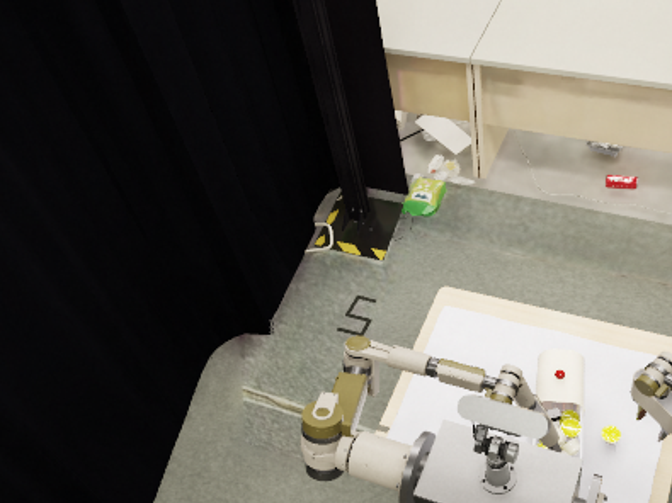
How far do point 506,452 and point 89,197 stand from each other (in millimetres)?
1715

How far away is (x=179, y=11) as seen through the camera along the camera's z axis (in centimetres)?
252.7

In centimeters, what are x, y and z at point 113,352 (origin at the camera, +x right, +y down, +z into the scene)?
(-73.6, 33.6, 264.9)

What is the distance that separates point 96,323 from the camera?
8.327 feet

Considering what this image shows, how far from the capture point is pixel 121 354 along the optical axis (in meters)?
2.677

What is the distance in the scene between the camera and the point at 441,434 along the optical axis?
1.482 m

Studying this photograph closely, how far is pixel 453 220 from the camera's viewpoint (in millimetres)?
3591

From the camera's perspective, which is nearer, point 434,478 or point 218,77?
point 434,478

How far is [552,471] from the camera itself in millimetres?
1390

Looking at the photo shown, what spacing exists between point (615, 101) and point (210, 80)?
1564mm

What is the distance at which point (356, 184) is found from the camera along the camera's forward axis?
348.5 centimetres

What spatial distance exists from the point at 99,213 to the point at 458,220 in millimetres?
1637

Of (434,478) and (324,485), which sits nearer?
(434,478)

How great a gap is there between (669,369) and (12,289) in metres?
1.666

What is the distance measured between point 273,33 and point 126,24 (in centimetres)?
92.2

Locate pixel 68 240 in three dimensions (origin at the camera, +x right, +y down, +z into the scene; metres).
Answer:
(-0.793, -0.031, 2.409)

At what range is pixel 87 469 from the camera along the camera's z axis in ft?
8.478

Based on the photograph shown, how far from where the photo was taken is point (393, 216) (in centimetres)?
362.3

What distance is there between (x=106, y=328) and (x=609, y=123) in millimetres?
2092

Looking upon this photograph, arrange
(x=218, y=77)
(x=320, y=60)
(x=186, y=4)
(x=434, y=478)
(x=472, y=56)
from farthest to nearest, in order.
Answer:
(x=472, y=56), (x=320, y=60), (x=218, y=77), (x=186, y=4), (x=434, y=478)

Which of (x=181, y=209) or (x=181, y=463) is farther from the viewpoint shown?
(x=181, y=463)

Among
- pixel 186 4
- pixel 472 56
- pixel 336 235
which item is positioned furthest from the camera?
pixel 336 235

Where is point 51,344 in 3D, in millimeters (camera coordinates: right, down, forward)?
(-827, 272, 2343)
